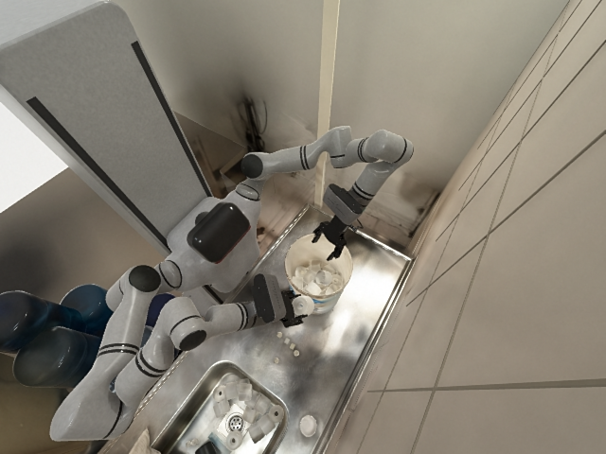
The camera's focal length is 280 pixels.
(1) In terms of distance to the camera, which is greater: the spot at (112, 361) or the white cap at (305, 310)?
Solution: The white cap at (305, 310)
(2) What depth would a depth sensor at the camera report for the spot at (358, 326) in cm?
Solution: 105.4 centimetres
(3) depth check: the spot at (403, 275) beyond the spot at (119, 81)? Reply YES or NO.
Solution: YES
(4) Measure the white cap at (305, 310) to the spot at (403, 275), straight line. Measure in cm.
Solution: 59.2 centimetres
